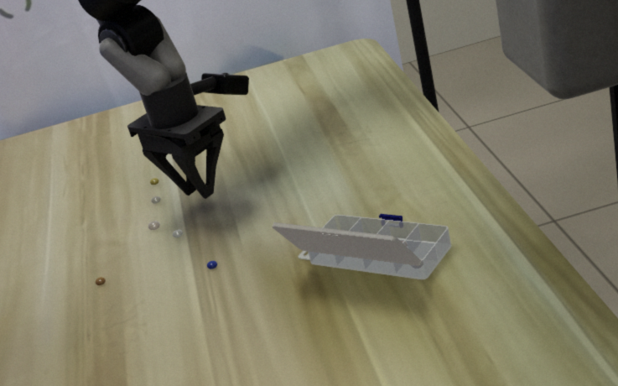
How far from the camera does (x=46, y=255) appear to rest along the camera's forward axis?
120.4 centimetres

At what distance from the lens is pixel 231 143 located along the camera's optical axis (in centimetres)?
136.8

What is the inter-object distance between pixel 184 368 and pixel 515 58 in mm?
529

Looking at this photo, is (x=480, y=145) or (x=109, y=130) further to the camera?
(x=480, y=145)

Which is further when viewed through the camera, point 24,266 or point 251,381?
point 24,266

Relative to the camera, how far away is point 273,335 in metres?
0.96

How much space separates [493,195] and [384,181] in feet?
0.45

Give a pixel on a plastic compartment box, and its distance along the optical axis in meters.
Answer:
(355,248), 0.983 meters

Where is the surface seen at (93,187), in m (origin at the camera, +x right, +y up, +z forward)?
(-0.284, 0.007, 1.344)

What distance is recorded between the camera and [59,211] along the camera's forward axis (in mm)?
1303

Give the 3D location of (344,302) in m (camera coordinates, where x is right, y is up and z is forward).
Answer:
(0.034, -0.105, 0.983)

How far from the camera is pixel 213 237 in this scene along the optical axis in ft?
3.78

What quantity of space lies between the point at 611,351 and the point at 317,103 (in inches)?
26.65

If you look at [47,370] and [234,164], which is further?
[234,164]

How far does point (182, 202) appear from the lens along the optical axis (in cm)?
124.7

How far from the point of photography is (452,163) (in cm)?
118.3

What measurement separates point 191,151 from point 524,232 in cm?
37.0

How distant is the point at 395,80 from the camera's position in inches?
56.49
